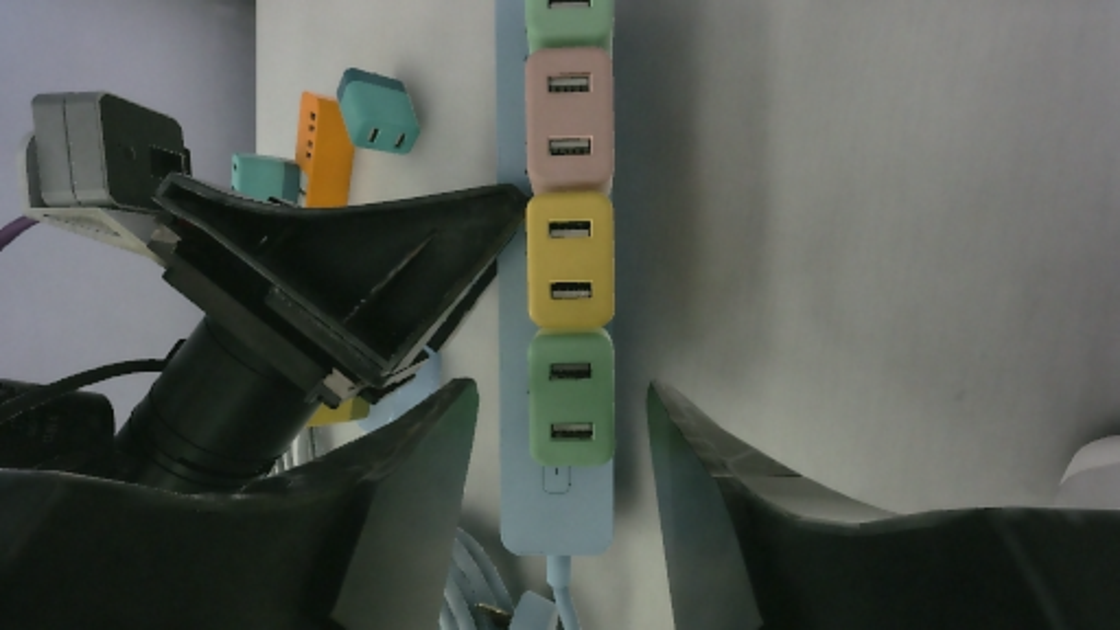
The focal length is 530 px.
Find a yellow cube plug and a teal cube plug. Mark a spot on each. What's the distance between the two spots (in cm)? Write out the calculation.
Yellow cube plug: at (565, 272), depth ≈ 15.7 cm
Teal cube plug: at (368, 99), depth ≈ 33.1 cm
Gap in the image plane ≈ 17.2 cm
Depth gap = 33.1 − 15.7 = 17.4 cm
Total distance = √(gap in the image plane² + depth gap²) = √(17.2² + 17.4²) = 24.5 cm
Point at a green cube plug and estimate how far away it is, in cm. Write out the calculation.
Pixel: (572, 401)
Edge pixels: (529, 395), (614, 395)
Size in pixels = 614 − 529 = 85 px
True size ≈ 2.5 cm
Distance = focal length × true size ÷ size in pixels = 530 × 2.5 ÷ 85 = 15.6 cm
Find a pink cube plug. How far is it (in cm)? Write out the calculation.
Pixel: (582, 117)
Edge pixels: (527, 123), (612, 120)
Size in pixels = √((612 − 527)² + (123 − 120)²) = 85 px
True size ≈ 2.5 cm
Distance = focal length × true size ÷ size in pixels = 530 × 2.5 ÷ 85 = 15.6 cm
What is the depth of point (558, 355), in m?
0.158
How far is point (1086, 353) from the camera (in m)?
0.120
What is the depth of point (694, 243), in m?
0.196
